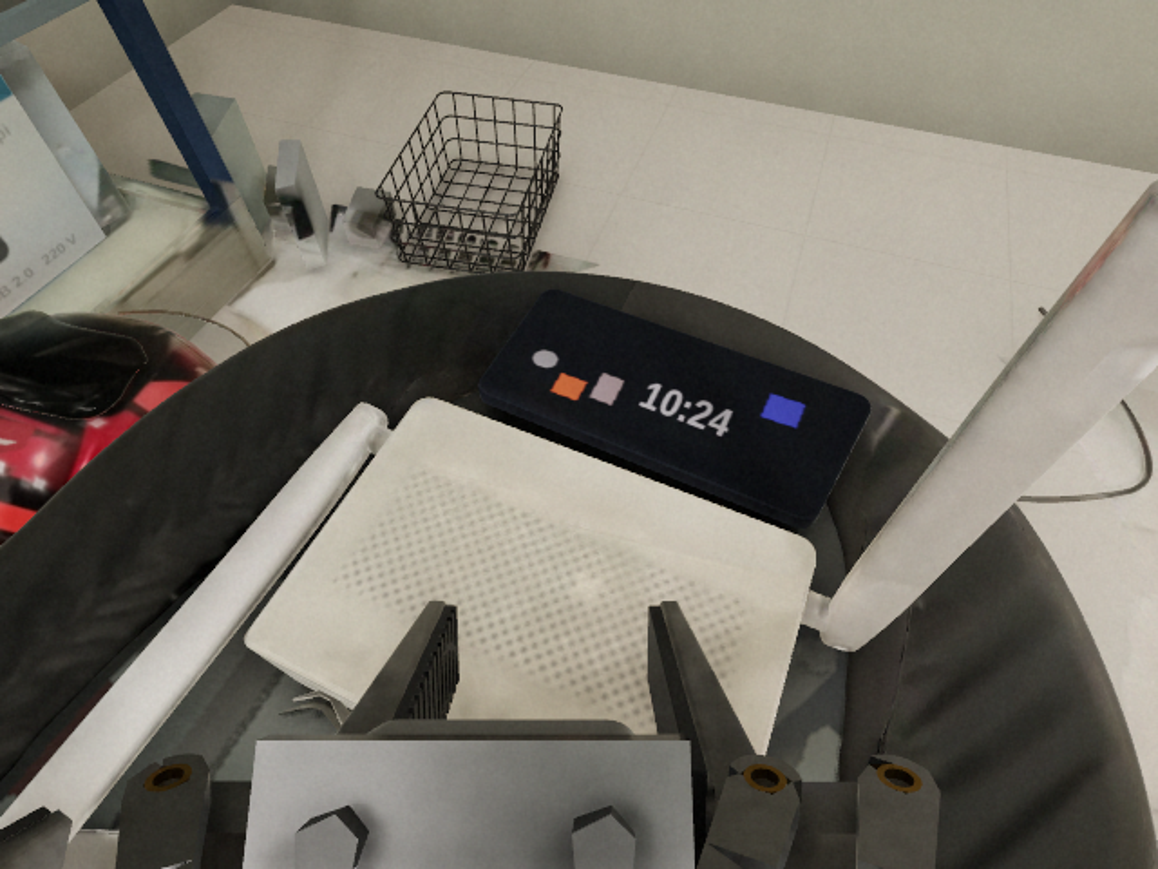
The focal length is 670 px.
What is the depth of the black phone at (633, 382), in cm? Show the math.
Physical size ≈ 14.6 cm
Endpoints: (512, 334), (842, 466)
Apparent size = √((842 - 512)² + (466 - 334)²) = 355 px
Depth = focal length × physical size / apparent size = 670 × 14.6 / 355 = 27.6 cm
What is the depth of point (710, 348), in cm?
29.0
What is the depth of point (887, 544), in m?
0.166
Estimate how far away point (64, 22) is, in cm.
114.0
